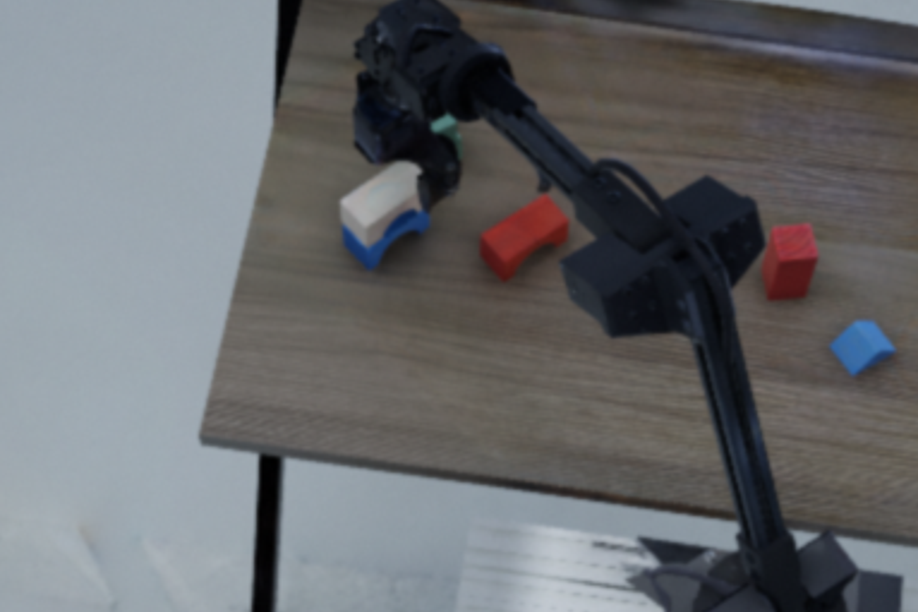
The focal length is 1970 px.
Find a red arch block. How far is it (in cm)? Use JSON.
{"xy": [552, 226], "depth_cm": 143.8}
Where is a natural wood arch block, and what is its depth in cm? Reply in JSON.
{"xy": [396, 181], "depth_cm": 141.7}
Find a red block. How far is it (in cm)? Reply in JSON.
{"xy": [787, 270], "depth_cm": 141.1}
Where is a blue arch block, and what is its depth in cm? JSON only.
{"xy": [375, 253], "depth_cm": 143.6}
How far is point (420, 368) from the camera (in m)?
1.42
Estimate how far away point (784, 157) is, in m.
1.51
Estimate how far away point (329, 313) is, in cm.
143.6
